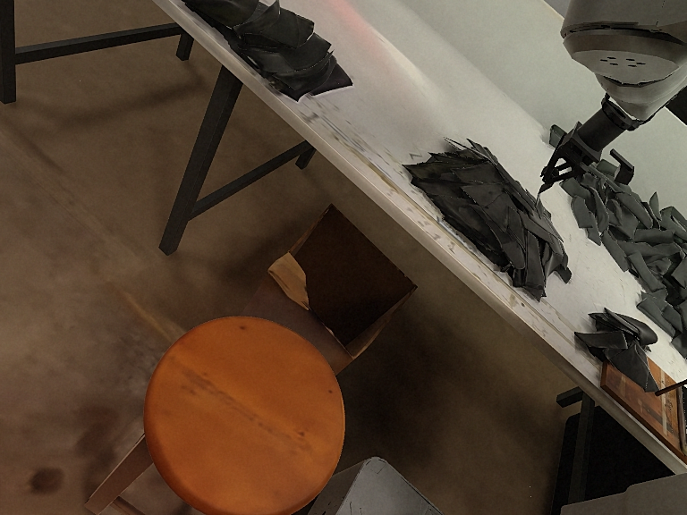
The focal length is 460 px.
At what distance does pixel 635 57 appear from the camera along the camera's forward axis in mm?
392

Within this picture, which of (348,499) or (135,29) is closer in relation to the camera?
(348,499)

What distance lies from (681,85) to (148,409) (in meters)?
0.83

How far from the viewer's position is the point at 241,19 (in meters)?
0.84

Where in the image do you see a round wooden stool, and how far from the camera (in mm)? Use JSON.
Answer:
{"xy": [275, 397], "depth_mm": 674}

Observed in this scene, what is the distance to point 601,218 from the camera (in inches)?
46.69

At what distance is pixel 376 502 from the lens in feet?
3.36

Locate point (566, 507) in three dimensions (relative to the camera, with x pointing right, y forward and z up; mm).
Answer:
(345, 705, -387)

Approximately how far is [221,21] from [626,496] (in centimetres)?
98.6

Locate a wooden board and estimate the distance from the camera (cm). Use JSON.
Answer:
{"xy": [657, 418], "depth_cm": 81.6}

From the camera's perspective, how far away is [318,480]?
2.092 feet

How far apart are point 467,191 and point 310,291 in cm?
70.2

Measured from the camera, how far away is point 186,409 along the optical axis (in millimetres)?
603

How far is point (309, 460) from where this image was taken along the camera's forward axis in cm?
64.7

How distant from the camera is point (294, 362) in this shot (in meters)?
0.72

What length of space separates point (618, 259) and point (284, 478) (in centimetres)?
97.4

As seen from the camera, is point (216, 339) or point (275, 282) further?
point (275, 282)

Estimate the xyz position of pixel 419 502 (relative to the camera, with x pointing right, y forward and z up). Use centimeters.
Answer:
(18.1, 107.8, -57.8)

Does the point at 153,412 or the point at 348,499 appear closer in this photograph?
the point at 153,412
